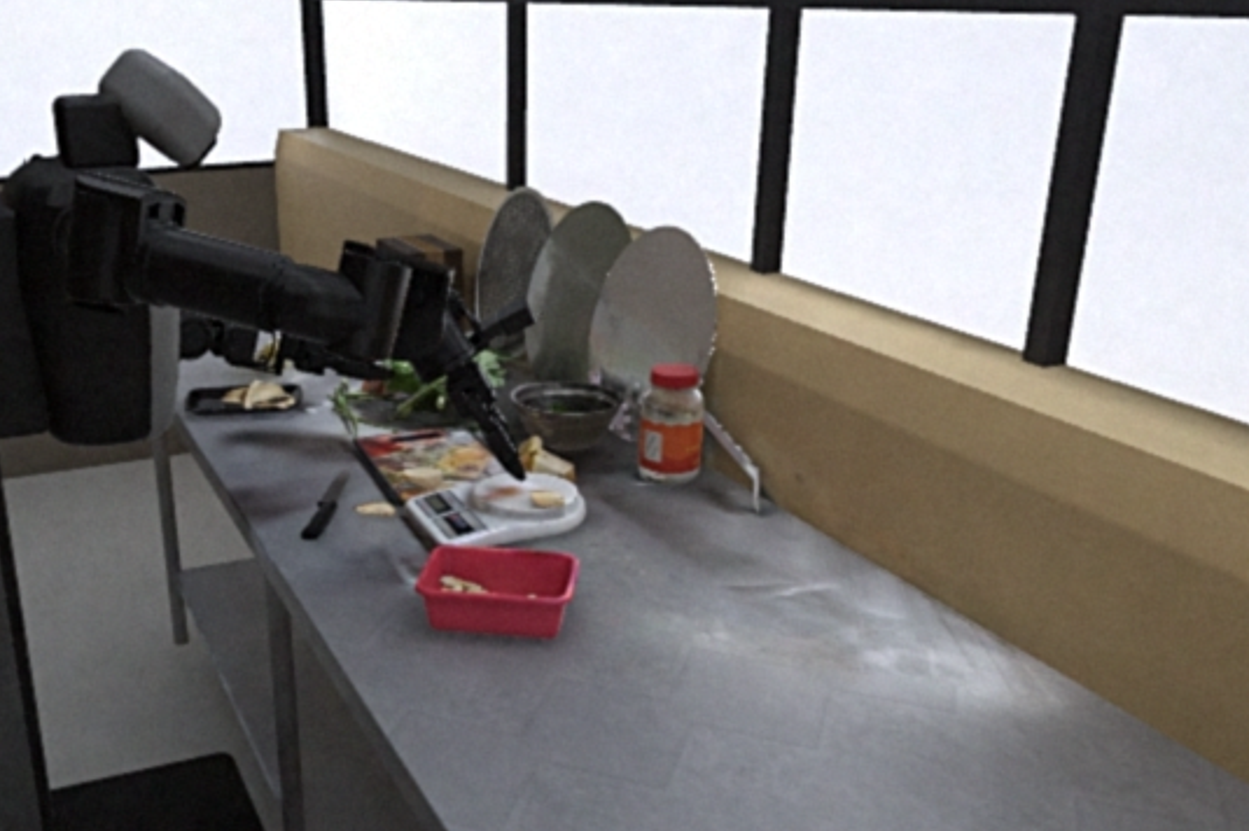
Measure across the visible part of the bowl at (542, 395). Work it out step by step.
Physical size ≈ 15.1 cm
Edge pixels: (520, 415), (613, 415)
Size in the image = 613 - 520 = 93 px
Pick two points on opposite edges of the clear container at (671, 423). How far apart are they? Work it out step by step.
Physical size ≈ 14.8 cm
Edge pixels: (668, 485), (673, 390)
Size in the image = sqrt((673 - 668)^2 + (485 - 390)^2) = 95 px
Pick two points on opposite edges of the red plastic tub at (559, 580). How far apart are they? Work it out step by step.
Physical size ≈ 18.7 cm
Edge pixels: (415, 584), (571, 597)
Size in the image = sqrt((571 - 415)^2 + (597 - 584)^2) = 157 px
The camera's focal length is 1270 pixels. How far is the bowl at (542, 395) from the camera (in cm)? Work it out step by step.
Distance = focal length * physical size / size in the image = 1270 * 15.1 / 93 = 206.2 cm
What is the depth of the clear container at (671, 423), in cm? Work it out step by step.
Distance = focal length * physical size / size in the image = 1270 * 14.8 / 95 = 197.9 cm
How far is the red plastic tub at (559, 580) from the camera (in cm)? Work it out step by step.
Distance = focal length * physical size / size in the image = 1270 * 18.7 / 157 = 151.3 cm
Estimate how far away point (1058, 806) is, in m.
1.197
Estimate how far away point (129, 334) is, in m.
1.542
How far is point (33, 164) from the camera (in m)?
1.605
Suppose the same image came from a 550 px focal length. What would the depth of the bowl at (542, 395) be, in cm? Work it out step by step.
Distance = focal length * physical size / size in the image = 550 * 15.1 / 93 = 89.3 cm
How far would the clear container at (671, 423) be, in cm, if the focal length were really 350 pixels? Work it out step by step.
Distance = focal length * physical size / size in the image = 350 * 14.8 / 95 = 54.5 cm
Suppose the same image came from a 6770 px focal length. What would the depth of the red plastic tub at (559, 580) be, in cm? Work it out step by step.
Distance = focal length * physical size / size in the image = 6770 * 18.7 / 157 = 806.4 cm
